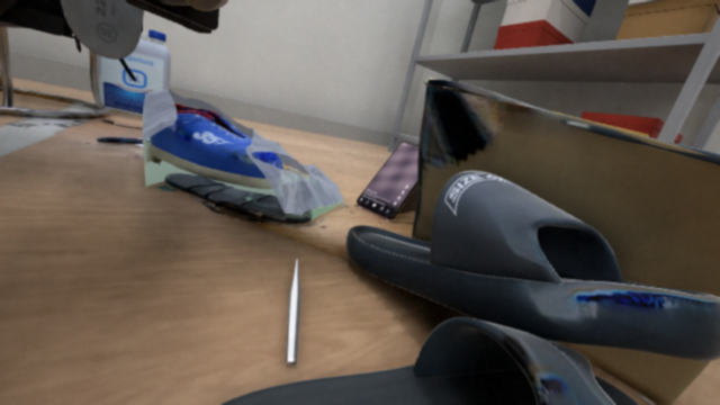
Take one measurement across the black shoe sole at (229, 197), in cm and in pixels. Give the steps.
True span: about 22.0 cm
Endpoints: (164, 180), (311, 219)
Span in the image = sqrt((311 - 164)^2 + (219 - 180)^2) = 152 px
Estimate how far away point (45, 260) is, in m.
0.216
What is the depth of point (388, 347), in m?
0.211
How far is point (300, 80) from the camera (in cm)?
172.5
